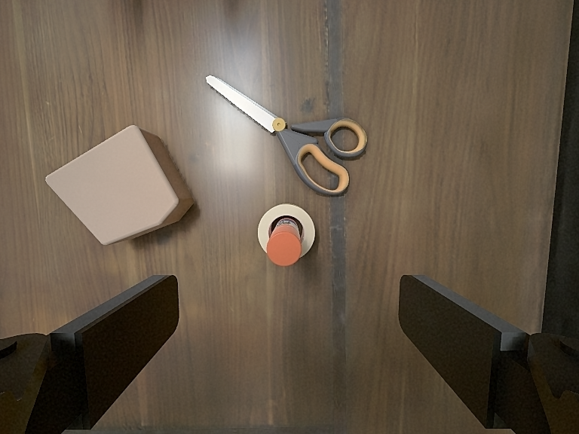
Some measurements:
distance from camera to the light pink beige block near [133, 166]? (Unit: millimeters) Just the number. 217
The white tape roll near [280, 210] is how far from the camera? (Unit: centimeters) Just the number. 23.2
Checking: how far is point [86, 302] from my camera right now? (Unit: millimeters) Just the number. 272
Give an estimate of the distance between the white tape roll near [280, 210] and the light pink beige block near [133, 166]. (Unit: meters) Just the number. 0.157
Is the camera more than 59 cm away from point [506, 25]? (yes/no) No.
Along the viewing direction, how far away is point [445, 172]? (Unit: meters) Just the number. 0.254
